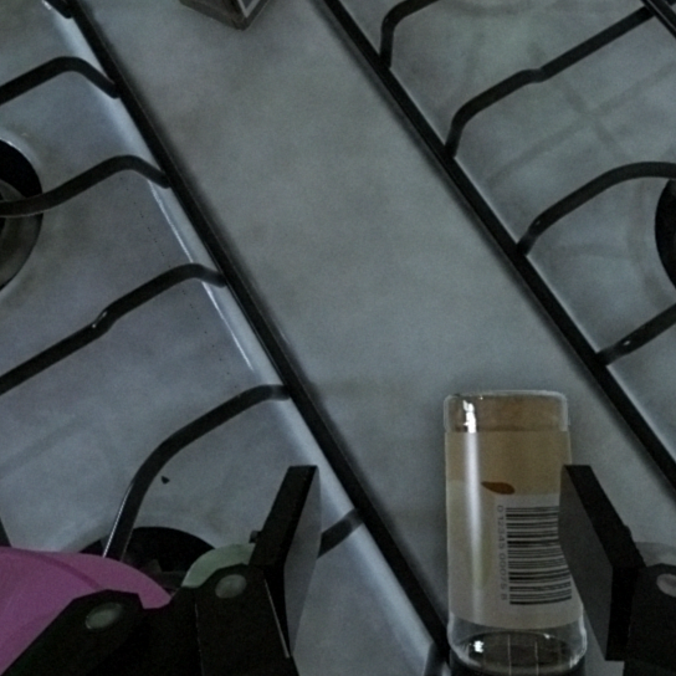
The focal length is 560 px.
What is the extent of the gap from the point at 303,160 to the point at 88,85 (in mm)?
140

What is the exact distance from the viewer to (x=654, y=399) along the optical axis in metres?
0.237

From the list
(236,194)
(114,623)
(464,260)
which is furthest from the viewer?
(236,194)

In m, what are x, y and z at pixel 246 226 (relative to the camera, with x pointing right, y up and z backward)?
(-0.038, 0.052, -0.256)

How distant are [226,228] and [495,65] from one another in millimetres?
164

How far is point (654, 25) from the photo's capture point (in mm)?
265

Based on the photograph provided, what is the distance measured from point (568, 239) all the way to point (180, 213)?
0.187m

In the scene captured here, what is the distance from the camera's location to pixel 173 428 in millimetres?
273

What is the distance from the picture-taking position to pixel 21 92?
0.843ft

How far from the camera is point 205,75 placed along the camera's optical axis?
0.894ft

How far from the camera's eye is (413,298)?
0.238m

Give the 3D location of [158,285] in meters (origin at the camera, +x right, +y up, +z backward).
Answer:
(-0.067, 0.023, -0.228)

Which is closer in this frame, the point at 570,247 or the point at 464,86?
the point at 570,247

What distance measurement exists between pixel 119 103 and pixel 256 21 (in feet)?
0.265

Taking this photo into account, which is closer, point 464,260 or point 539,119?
point 464,260

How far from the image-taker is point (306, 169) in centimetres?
25.6

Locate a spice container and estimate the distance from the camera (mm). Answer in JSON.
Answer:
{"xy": [511, 446], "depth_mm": 179}

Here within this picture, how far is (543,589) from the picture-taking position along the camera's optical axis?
17.2cm
